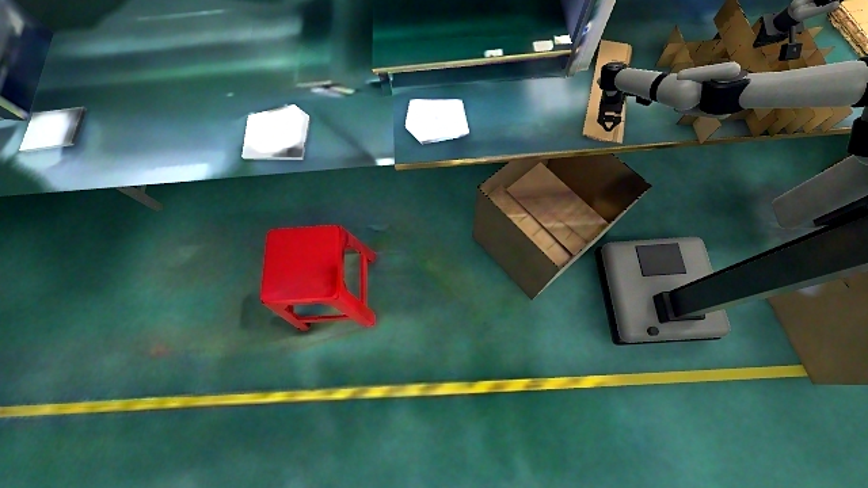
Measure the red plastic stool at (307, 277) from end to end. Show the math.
True size ~ 48.0 cm
Opposite edges: (262, 277), (365, 277)
Size in pixels = 365 - 262 = 103 px
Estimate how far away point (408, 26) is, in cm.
135.1
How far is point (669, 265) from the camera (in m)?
1.751
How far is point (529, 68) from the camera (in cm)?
140.3
